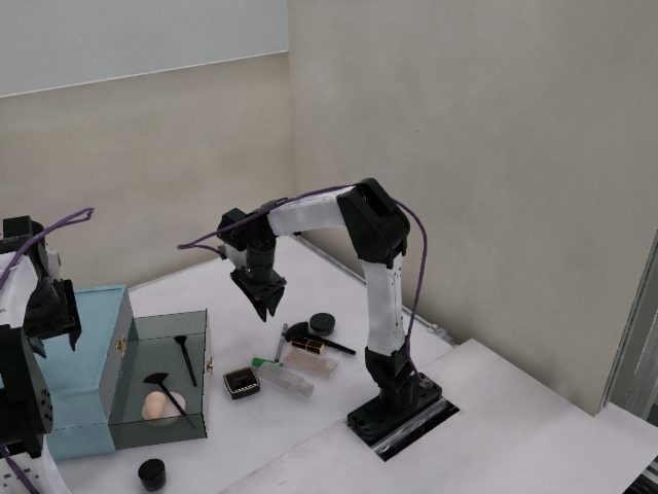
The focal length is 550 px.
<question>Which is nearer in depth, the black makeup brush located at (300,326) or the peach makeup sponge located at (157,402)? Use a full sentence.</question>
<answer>Of the black makeup brush located at (300,326) and the peach makeup sponge located at (157,402), the camera is closer to the peach makeup sponge.</answer>
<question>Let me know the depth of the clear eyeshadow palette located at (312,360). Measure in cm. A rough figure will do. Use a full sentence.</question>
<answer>The clear eyeshadow palette located at (312,360) lies at roughly 122cm from the camera.</answer>
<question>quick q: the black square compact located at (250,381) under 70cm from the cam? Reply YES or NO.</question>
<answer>NO</answer>
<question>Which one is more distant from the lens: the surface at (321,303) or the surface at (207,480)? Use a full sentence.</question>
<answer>As for the surface at (321,303) and the surface at (207,480), the farther away is the surface at (321,303).</answer>
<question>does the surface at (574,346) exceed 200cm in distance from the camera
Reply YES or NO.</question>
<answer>NO</answer>
